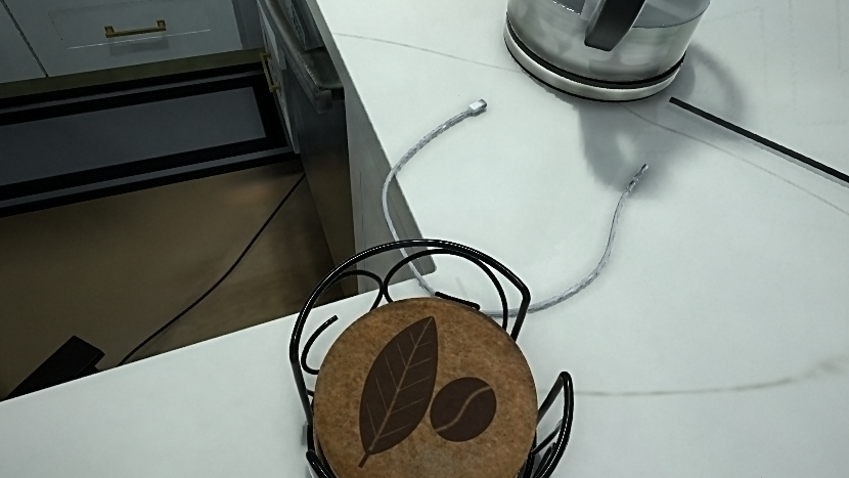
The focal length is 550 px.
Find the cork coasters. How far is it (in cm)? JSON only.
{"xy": [452, 380], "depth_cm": 24.5}
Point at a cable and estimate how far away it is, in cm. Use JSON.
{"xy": [610, 244], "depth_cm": 35.8}
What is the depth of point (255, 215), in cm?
146.4
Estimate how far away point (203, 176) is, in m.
1.517
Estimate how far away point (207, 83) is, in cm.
173.5
